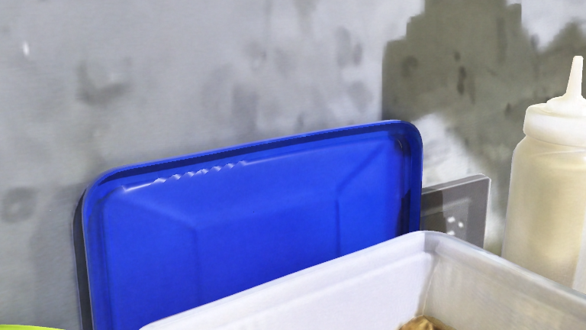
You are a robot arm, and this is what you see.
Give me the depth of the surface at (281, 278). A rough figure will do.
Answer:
44 cm.
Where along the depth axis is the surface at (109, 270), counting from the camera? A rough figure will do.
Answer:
41 cm.
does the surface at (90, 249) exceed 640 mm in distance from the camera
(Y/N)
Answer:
N.
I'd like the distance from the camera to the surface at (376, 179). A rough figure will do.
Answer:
51 cm.
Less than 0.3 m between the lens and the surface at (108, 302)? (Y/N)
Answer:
N.
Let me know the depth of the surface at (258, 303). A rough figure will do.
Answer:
43 cm.
